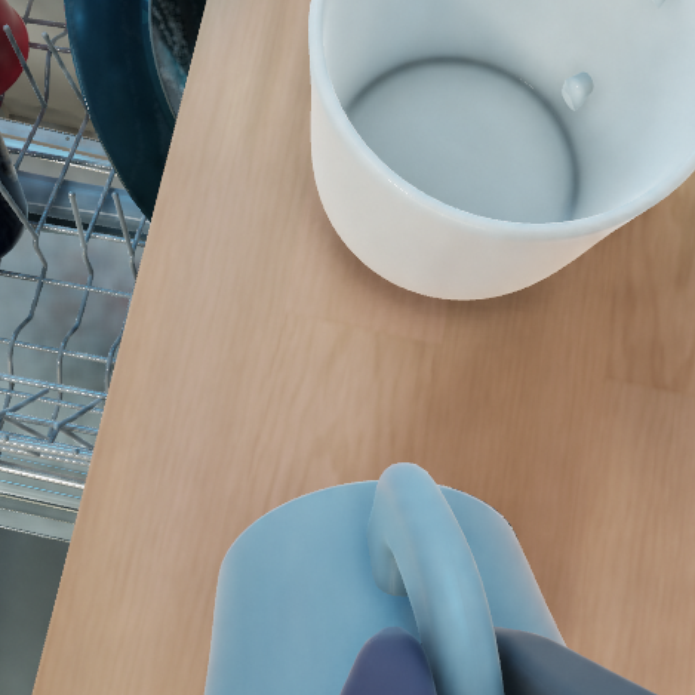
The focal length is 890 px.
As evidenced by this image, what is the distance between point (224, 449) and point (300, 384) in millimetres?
31

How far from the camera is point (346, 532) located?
0.18 meters

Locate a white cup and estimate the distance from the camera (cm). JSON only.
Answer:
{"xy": [560, 27], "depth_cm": 27.8}

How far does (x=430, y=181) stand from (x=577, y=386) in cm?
8.0

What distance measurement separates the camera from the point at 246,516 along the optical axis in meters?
0.27

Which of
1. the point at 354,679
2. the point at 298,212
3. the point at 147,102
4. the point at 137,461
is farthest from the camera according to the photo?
the point at 147,102

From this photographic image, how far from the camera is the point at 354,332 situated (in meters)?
0.28

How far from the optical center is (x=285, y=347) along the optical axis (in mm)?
280

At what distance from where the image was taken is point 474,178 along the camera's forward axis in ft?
0.96

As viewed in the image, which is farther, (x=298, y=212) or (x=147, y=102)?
(x=147, y=102)

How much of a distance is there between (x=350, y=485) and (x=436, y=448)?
0.09 m

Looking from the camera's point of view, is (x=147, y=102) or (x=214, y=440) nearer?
(x=214, y=440)

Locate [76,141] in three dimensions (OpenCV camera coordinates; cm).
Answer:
(-18.5, -14.1, 59.7)

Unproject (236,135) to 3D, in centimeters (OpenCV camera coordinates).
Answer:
(-3.7, -7.0, 29.5)

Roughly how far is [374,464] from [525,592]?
0.09 m

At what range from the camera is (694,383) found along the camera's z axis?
0.954ft

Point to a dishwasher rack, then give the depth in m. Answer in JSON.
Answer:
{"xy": [105, 214], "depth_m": 0.581}

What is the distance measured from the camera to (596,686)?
11.4 centimetres

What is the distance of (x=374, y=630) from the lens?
0.535 ft
